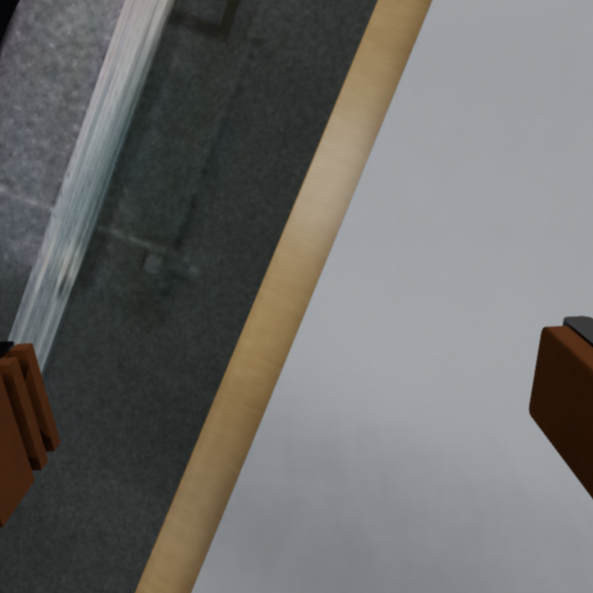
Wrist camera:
- I'd like the distance from the camera to the spot at pixel (389,459). (in inches) Round it. Answer in JSON.
- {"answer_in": 10}
- I'd like the distance from the camera to the spot at pixel (121,503). (in inches) Round it. Answer in JSON.
- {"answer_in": 36}
- I'd like the distance from the camera to the spot at pixel (63,164). (in inches) Round it. Answer in JSON.
- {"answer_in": 38}
- I'd like the distance from the camera to the spot at pixel (156,83). (in inches) Round it. Answer in JSON.
- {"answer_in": 37}
- I'd like the distance from the camera to the spot at pixel (466,47). (in inches) Round it. Answer in JSON.
- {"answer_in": 10}
- I'd like the distance from the camera to the spot at pixel (50,255). (in inches) Round it. Answer in JSON.
- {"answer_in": 37}
- Based on this photo, what's the distance between the spot at pixel (63,164) and the spot at pixel (561,443), in inches? Round it. Answer in JSON.
- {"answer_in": 41}
- I'm wondering how far the spot at pixel (50,255) is from the spot at pixel (156,83). (in inches) Round it. Answer in JSON.
- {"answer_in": 14}
